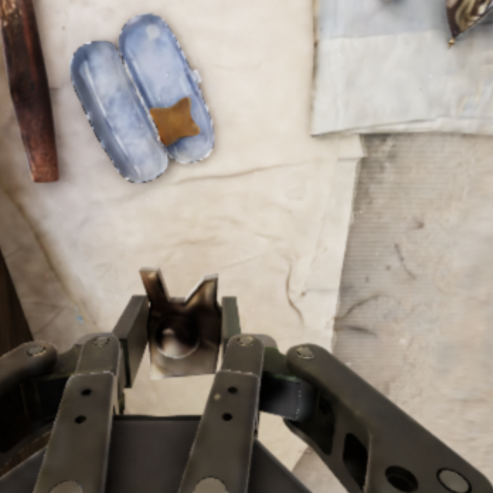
Query: I'm wondering whether the blue open glasses case at (143, 155) is less wide than 5.3 cm.
Result: no
Query: what is distance of the brown scrap at (173, 126) to the camera
Measure in cm. A rough figure will do.
Result: 41 cm
